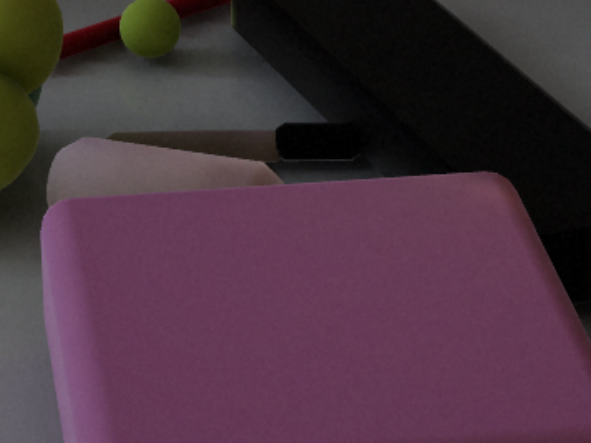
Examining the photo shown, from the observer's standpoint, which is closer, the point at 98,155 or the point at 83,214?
the point at 83,214

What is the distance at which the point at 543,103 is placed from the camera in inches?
26.39

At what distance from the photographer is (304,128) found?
68.0 centimetres

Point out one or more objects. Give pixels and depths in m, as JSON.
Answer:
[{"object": "long black box", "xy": [356, 72], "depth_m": 0.686}, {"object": "small green ball", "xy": [146, 15], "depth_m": 0.729}]

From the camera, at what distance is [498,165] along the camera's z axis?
0.64 metres

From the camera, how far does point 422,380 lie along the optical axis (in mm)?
529

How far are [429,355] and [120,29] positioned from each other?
217 millimetres

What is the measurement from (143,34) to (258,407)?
22.2 centimetres

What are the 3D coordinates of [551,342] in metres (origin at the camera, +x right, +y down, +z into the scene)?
(0.043, 0.020, 0.541)

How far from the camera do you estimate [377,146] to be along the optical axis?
0.67 meters

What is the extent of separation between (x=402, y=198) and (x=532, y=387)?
0.253 ft

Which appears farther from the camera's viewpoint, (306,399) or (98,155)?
(98,155)

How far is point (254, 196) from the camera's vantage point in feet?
1.95

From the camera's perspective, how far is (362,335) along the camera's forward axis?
1.785 ft

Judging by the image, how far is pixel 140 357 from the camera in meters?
0.54

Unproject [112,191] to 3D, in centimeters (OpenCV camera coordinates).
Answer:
(-3.6, -0.6, 63.7)

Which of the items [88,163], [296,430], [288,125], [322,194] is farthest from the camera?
[288,125]

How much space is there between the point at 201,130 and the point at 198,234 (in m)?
0.10
